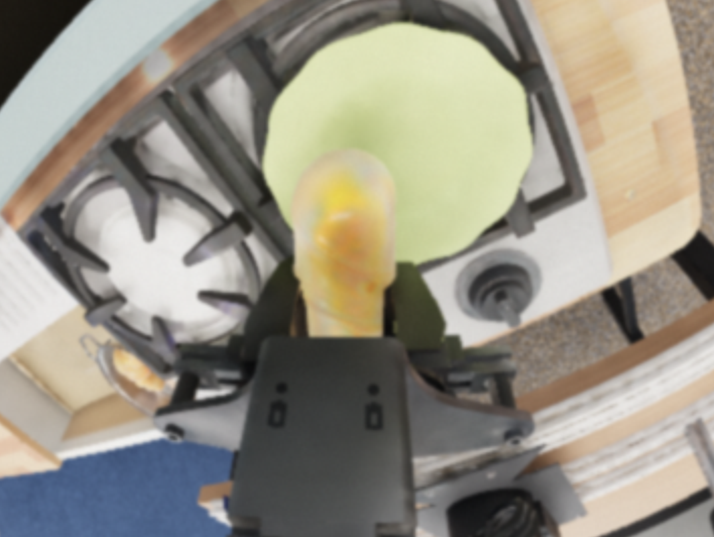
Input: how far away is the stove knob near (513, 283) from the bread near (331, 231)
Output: 128 mm
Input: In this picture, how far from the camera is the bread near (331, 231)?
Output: 117 mm
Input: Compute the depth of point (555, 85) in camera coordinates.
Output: 162 mm
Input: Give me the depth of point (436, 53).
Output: 133 mm
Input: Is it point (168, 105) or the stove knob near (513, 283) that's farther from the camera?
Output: The stove knob near (513, 283)
